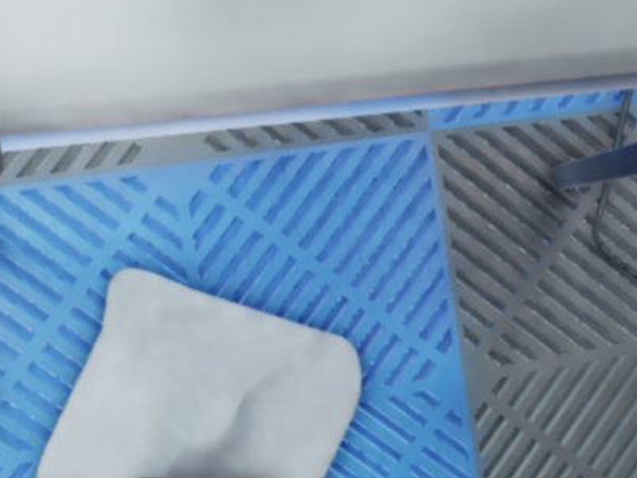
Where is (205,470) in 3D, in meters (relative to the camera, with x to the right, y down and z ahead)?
(-0.083, 0.171, 0.551)

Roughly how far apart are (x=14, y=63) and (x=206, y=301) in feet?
1.375

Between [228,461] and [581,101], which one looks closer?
[228,461]

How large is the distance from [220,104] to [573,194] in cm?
51.7

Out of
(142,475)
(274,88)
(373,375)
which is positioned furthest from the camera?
(373,375)

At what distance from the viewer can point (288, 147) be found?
572 mm

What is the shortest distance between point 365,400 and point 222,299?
0.455ft

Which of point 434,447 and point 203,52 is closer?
point 203,52

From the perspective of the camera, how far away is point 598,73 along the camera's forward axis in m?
0.134

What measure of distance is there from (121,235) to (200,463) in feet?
0.584

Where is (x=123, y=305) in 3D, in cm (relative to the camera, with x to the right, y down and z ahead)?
(-14.2, 4.9, 54.4)

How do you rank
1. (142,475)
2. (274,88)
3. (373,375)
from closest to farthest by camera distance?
(274,88) → (142,475) → (373,375)

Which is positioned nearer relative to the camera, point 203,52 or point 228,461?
point 203,52

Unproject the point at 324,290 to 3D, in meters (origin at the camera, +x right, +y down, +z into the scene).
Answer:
(0.005, 0.040, 0.583)

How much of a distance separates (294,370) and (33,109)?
0.443m

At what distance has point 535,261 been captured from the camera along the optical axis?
0.600 m

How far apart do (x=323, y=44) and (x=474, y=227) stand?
47.6 centimetres

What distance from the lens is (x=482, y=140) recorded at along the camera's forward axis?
0.592 metres

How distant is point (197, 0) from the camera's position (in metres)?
0.139

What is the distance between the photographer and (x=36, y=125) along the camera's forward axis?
0.459 feet

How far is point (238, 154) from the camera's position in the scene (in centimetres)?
56.8

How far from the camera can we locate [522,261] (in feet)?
1.963

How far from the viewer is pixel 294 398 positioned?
0.563 meters
